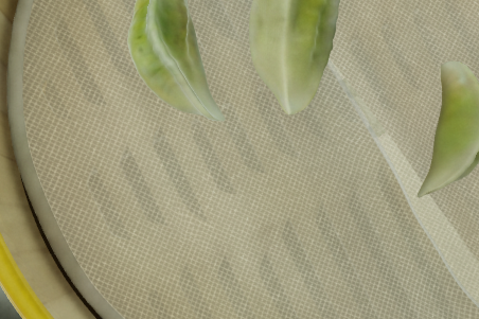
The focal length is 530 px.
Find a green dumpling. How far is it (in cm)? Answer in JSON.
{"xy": [283, 29], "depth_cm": 17.9}
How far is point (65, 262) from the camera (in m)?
0.187
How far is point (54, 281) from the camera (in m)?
0.179
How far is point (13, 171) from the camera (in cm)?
18.7
